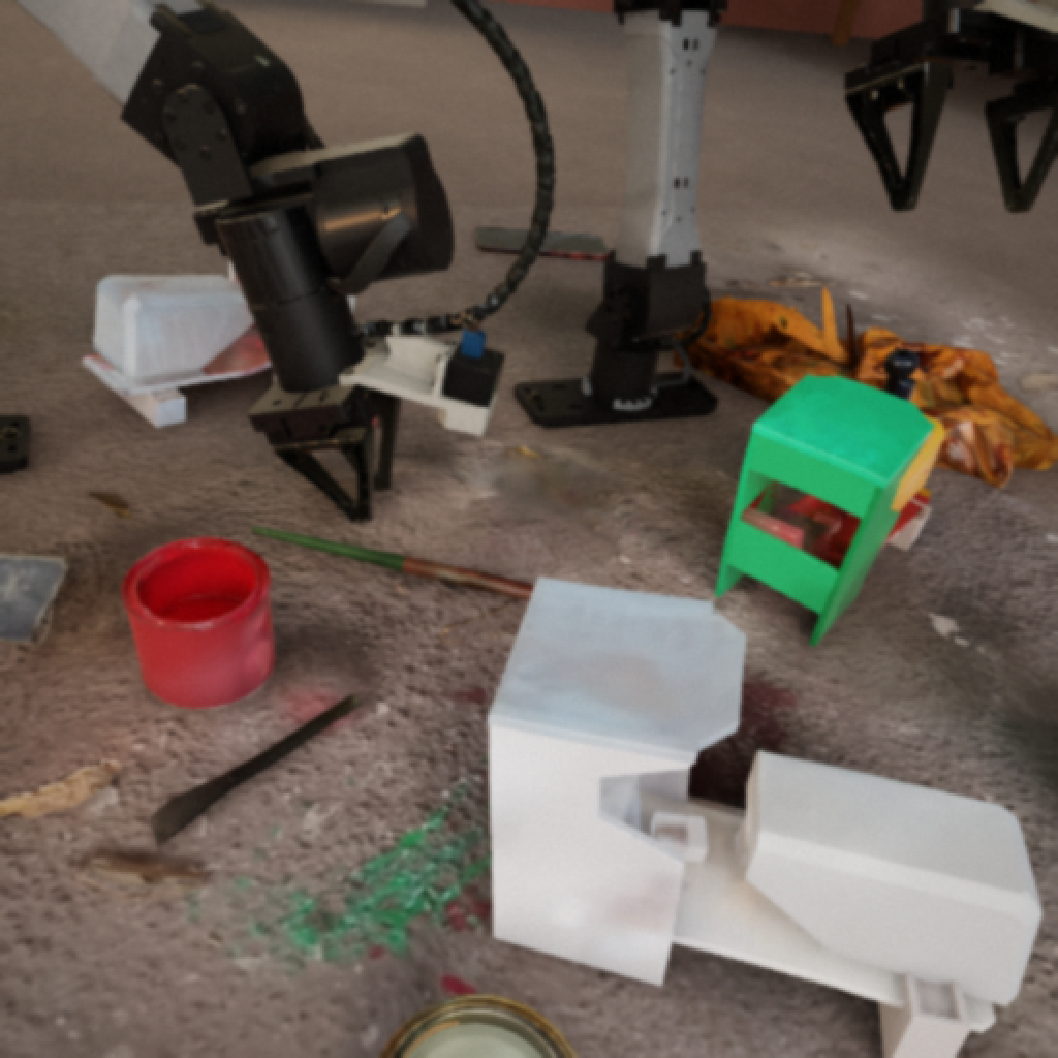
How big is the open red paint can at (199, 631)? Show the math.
Actual span ≈ 10.3 cm
Endpoints: (192, 537), (206, 710)
Span in the image = √((206 − 192)² + (710 − 537)²) = 174 px
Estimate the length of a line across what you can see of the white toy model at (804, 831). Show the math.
Actual span ≈ 23.3 cm
Endpoints: (489, 735), (1039, 903)
Span in the image = √((1039 − 489)² + (903 − 735)²) = 575 px
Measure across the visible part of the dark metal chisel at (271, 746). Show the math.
Actual span ≈ 12.3 cm
Endpoints: (152, 831), (339, 700)
Span in the image = √((339 − 152)² + (831 − 700)²) = 228 px
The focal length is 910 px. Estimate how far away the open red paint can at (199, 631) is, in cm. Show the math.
Depth = focal length × actual span / span in the image = 910 × 10.3 / 174 = 53.9 cm
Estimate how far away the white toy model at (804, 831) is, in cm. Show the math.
Depth = focal length × actual span / span in the image = 910 × 23.3 / 575 = 36.9 cm
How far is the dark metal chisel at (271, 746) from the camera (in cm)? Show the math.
Depth = focal length × actual span / span in the image = 910 × 12.3 / 228 = 49.1 cm
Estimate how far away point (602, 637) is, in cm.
38.5
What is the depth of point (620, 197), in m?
1.520
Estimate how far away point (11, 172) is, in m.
1.245
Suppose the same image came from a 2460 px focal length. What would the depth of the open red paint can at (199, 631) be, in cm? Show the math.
Depth = focal length × actual span / span in the image = 2460 × 10.3 / 174 = 145.6 cm
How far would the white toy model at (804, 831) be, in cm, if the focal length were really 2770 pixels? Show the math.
Depth = focal length × actual span / span in the image = 2770 × 23.3 / 575 = 112.2 cm
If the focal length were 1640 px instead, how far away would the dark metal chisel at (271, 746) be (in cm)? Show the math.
Depth = focal length × actual span / span in the image = 1640 × 12.3 / 228 = 88.5 cm
